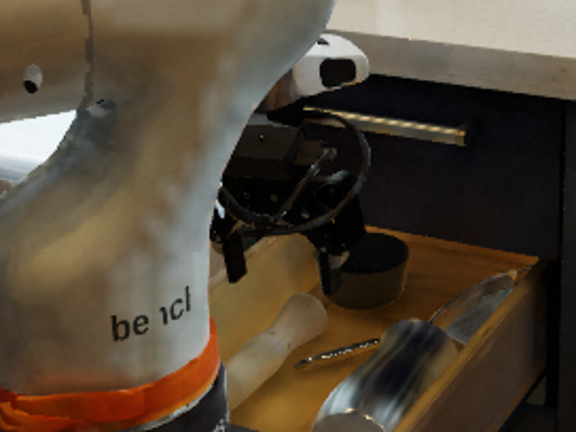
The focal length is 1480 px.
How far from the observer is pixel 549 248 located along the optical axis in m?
1.267

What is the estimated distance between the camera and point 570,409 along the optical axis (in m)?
1.319

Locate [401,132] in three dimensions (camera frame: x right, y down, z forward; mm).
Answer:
(96, -71, 1253)

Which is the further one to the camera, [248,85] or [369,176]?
[369,176]

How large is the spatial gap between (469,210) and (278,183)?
202 mm

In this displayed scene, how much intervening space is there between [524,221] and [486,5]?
197mm

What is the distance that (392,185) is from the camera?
1321 mm

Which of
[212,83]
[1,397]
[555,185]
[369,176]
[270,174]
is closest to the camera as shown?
[212,83]

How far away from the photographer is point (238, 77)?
62.6cm

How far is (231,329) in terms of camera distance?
1.362m

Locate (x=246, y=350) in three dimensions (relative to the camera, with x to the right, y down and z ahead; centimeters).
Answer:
(-3.7, 11.9, 131.2)

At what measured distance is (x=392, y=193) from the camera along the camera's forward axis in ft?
4.345

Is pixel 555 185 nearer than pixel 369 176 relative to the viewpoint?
Yes

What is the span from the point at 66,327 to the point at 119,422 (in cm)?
5.2

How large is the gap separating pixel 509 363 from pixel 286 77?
1.105 ft

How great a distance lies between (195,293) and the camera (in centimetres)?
66.8

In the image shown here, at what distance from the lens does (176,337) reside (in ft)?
2.175
